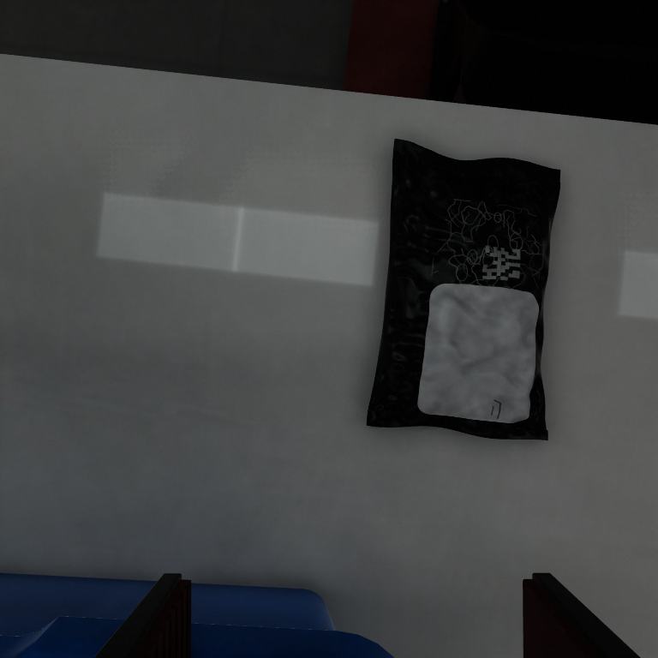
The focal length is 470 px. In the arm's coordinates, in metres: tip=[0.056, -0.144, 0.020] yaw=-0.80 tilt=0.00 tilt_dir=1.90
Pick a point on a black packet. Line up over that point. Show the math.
Black packet: at (488, 298)
Where the gripper would land: (344, 488)
Offset right in the image ≈ 0.061 m
Offset up in the image ≈ 0.089 m
Image right, in the arm's axes = (cos(yaw), sin(yaw)) = (cos(-0.80), sin(-0.80)) = (0.697, -0.717)
Image up, in the arm's axes = (-sin(yaw), cos(yaw)) = (0.717, 0.697)
Move = offset right × image right + offset up × image up = 0.061 × (0.697, -0.717) + 0.089 × (0.717, 0.697) = (0.106, 0.018) m
Goal = tip + move = (0.056, -0.144) + (0.106, 0.018) = (0.162, -0.126) m
Distance to move = √(0.106² + 0.018²) = 0.108 m
Lined up to begin with (within 0.02 m)? 0.108 ≥ 0.02, so no
